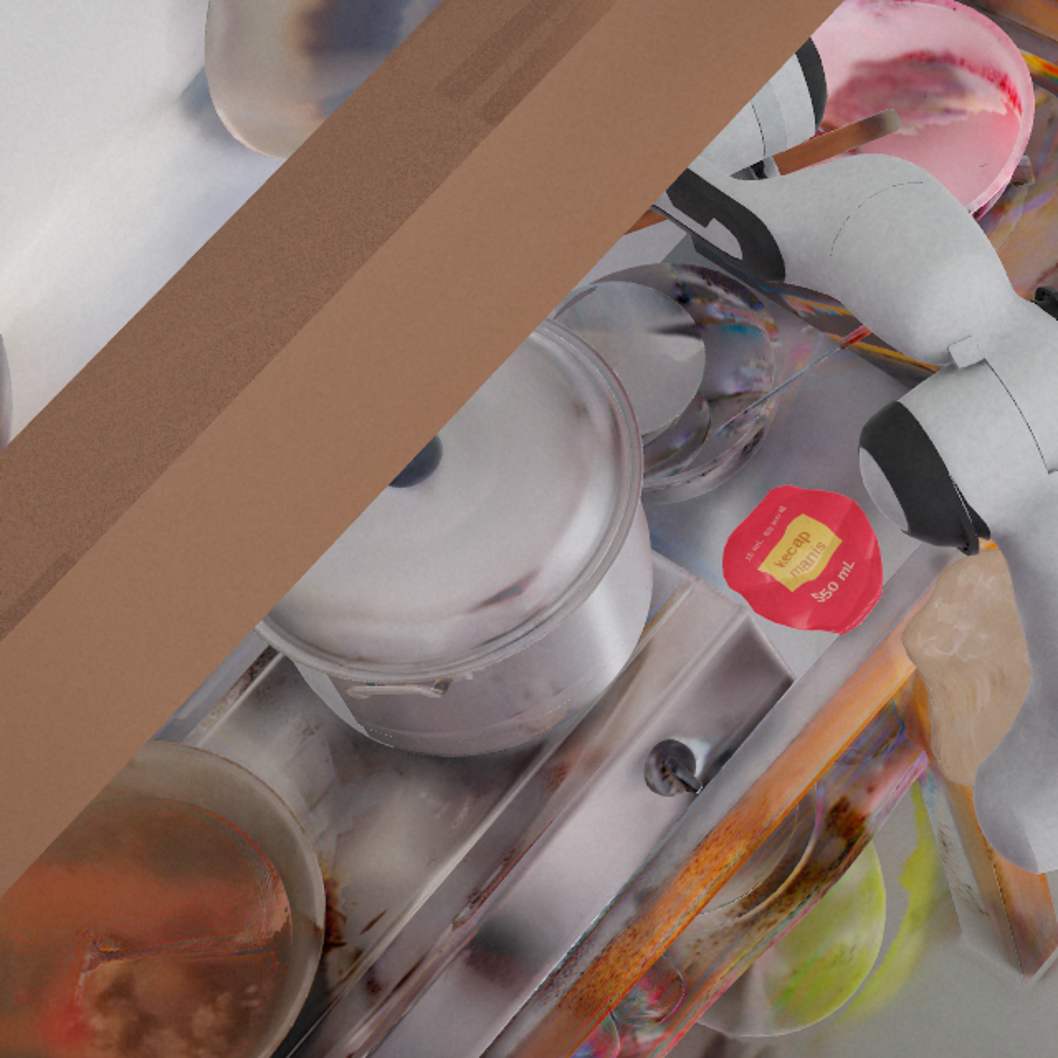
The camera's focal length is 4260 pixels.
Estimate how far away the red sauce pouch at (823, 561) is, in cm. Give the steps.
True size ≈ 14.3 cm
Edges: (725, 545), (882, 572)
Apparent size = √((882 − 725)² + (572 − 545)²) = 159 px
Distance = focal length × true size / apparent size = 4260 × 14.3 / 159 = 383.1 cm
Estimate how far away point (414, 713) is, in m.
3.435
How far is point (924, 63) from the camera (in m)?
3.782
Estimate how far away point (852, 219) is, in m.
3.008
